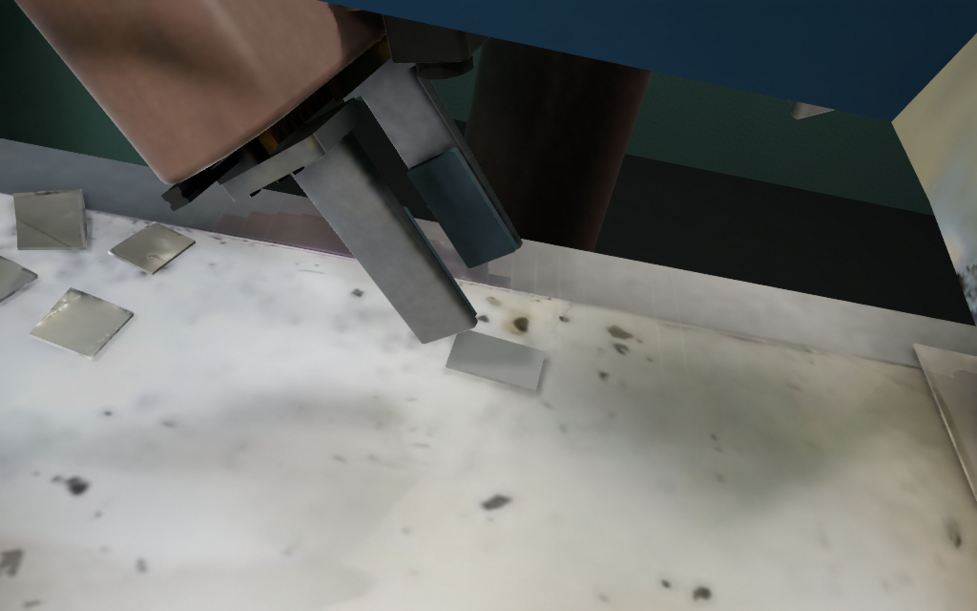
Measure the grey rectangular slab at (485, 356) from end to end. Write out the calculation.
Actual size ≈ 3.3 cm
Edges: (452, 347), (540, 372)
Apparent size = sqrt((540 - 452)^2 + (372 - 347)^2) = 91 px
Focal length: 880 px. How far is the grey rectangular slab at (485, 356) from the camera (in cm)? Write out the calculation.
Distance = focal length * actual size / apparent size = 880 * 3.3 / 91 = 31.9 cm
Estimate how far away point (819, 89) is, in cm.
15.9
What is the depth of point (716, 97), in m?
1.90
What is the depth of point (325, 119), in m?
0.24
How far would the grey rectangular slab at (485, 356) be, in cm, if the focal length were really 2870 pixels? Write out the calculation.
Distance = focal length * actual size / apparent size = 2870 * 3.3 / 91 = 104.1 cm
